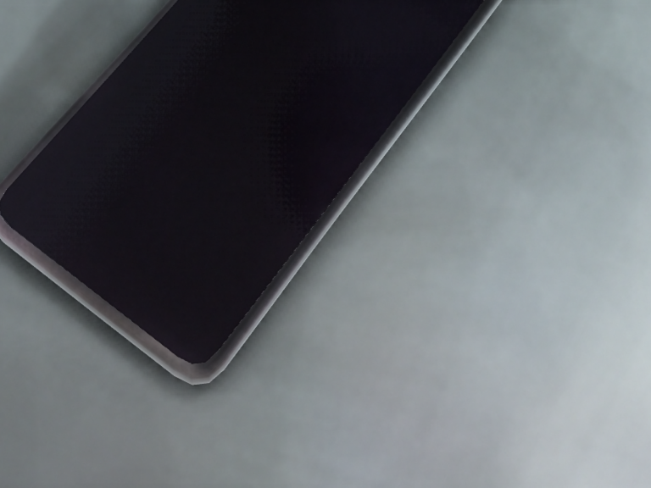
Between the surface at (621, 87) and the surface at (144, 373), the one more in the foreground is the surface at (144, 373).
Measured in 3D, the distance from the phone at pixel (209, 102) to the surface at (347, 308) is 0.065 meters.
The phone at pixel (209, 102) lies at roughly 0.304 meters from the camera.
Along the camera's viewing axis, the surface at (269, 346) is 0.295 meters out.
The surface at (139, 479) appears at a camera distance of 0.279 meters.
